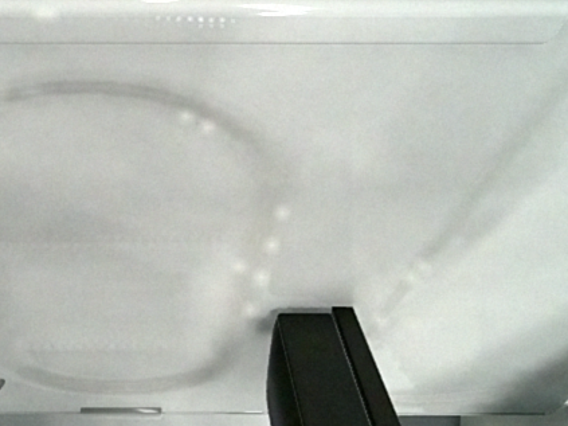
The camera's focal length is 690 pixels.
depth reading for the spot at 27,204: 101 millimetres
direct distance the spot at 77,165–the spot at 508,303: 97 millimetres
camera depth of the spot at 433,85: 84 millimetres
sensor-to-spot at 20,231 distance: 108 millimetres
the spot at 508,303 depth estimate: 152 millimetres
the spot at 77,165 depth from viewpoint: 93 millimetres
